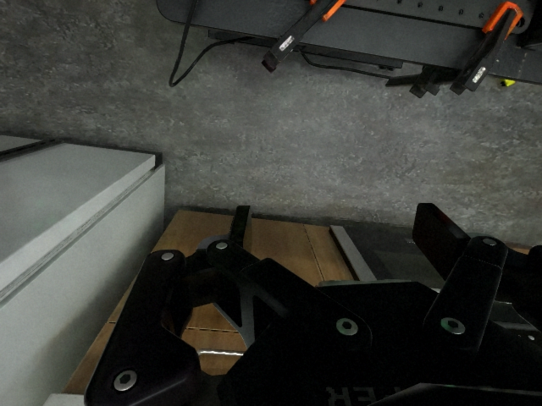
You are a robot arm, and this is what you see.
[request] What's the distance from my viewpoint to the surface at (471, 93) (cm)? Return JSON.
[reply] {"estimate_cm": 113.7}
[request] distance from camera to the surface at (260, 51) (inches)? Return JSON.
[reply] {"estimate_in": 41.6}
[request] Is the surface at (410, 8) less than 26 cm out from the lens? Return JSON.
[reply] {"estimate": false}
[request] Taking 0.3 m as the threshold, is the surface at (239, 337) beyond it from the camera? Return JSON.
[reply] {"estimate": true}
